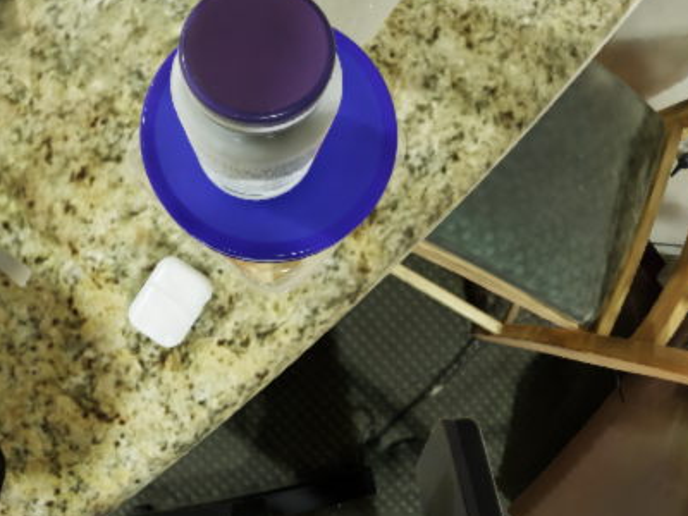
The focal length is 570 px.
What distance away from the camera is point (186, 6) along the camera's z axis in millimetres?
405

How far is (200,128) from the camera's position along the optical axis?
15.0 centimetres

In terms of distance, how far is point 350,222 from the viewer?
24.2 centimetres

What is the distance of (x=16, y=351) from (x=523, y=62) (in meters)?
0.47

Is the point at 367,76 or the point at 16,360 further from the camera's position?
the point at 16,360

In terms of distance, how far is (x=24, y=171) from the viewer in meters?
0.38

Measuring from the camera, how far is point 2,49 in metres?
0.38

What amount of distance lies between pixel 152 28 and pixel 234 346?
251mm

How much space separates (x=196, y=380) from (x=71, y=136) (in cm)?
20.6

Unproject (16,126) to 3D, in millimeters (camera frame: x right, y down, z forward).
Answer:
(-250, -100, 381)

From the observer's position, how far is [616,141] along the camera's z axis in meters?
0.82

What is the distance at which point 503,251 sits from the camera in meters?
0.80

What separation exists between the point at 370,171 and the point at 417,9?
255mm

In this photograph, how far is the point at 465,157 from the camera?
0.43m

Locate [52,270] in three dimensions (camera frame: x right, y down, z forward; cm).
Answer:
(-21.3, 1.2, 38.3)
